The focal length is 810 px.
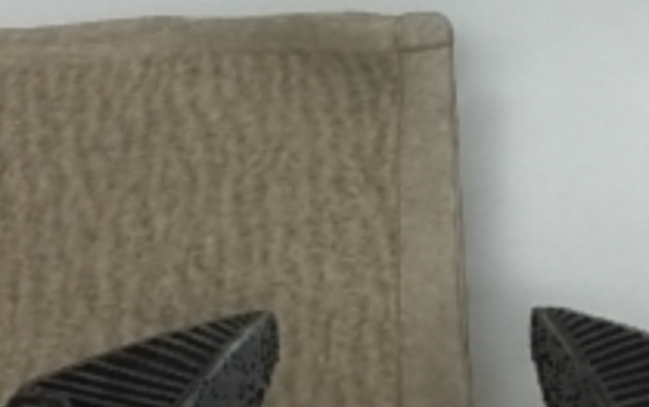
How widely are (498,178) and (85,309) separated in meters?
0.131

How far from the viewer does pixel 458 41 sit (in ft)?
0.944

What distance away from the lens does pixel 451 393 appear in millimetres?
201

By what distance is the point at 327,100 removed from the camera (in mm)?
272

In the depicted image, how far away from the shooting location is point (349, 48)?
0.886 ft

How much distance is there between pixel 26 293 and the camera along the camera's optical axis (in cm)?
25.8

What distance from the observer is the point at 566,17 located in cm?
28.5

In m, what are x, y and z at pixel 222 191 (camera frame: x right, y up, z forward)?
(-0.031, 0.004, 0.259)

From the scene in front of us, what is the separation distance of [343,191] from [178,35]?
3.51 inches

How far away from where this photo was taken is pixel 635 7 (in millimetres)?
282

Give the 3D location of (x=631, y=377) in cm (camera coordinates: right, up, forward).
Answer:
(4.8, -2.7, 12.2)

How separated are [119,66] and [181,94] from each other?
0.096 ft

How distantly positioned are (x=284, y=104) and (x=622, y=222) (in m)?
0.116

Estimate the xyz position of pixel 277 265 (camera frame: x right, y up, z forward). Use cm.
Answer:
(-1.3, -1.8, 24.1)

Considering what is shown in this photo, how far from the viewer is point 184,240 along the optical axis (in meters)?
0.254

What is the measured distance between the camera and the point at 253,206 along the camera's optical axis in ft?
0.833
